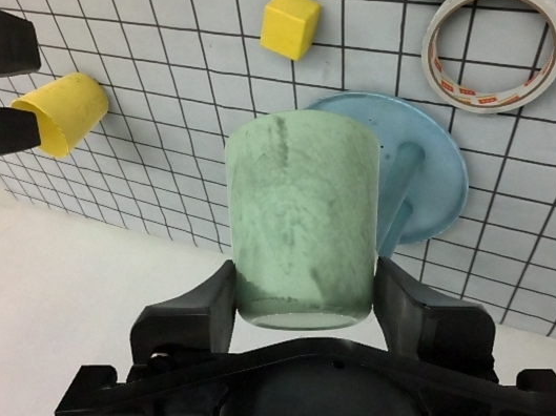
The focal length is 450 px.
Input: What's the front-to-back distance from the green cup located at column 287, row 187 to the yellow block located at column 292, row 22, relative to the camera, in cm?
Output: ~15.6 cm
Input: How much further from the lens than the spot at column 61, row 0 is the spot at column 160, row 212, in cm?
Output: ~20.2 cm
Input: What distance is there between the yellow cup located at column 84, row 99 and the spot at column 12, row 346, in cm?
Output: ~36.0 cm
